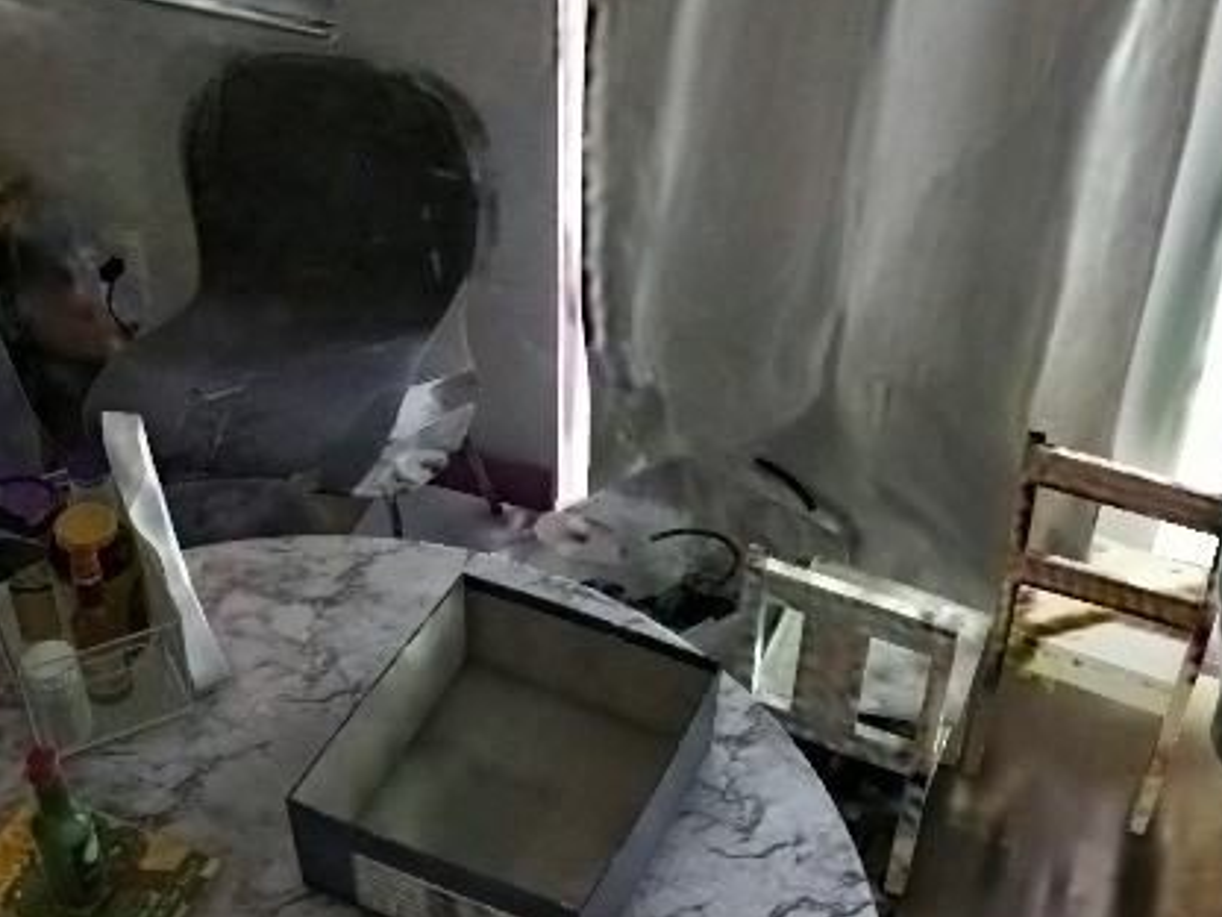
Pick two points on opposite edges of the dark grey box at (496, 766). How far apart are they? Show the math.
Physical span ≈ 29.3 cm
Edge pixels: (355, 708), (663, 836)
Span in pixels = √((663 - 355)² + (836 - 708)²) = 334 px
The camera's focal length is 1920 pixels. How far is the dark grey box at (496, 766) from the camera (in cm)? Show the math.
Distance = focal length × physical span / span in pixels = 1920 × 29.3 / 334 = 168.4 cm
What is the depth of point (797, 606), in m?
2.319
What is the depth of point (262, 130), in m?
2.704
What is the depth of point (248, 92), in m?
2.674
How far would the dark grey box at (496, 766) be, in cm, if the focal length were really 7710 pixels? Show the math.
Distance = focal length × physical span / span in pixels = 7710 × 29.3 / 334 = 676.4 cm
